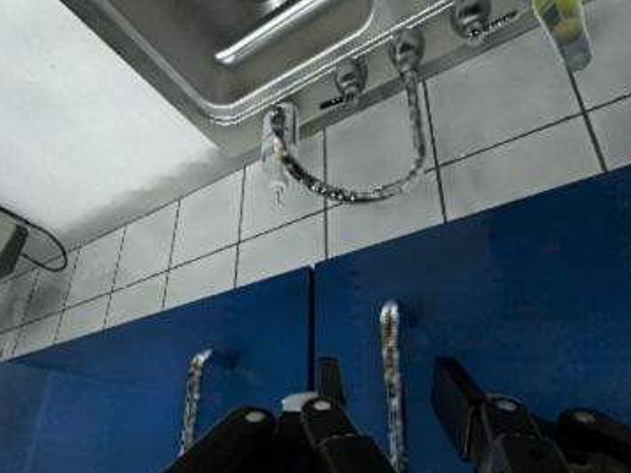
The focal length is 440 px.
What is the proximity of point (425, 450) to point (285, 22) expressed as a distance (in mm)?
860

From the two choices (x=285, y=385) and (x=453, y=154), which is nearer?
(x=285, y=385)

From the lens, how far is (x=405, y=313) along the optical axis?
19.0cm

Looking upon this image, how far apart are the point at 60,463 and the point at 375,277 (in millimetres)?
256

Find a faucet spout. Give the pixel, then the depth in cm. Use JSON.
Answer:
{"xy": [280, 147], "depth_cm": 60.5}

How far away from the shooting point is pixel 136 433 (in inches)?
10.20

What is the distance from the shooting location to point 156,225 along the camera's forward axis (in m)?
1.10

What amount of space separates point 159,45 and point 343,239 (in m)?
0.46

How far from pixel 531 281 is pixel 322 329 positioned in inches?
3.96

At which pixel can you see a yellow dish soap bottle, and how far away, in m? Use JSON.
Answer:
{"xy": [557, 11], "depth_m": 0.670}

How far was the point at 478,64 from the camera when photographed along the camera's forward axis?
79.0 centimetres

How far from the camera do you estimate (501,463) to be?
90 millimetres

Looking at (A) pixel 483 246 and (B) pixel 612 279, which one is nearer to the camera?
(B) pixel 612 279

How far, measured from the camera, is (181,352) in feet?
0.90

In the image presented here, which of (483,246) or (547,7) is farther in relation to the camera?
(547,7)

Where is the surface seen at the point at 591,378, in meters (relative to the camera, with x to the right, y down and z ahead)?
(0.100, 0.053, 0.153)

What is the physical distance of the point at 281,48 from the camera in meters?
0.88

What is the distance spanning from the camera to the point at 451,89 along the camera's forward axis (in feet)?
2.60

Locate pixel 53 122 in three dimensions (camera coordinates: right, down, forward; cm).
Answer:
(-51.5, -21.0, 91.9)
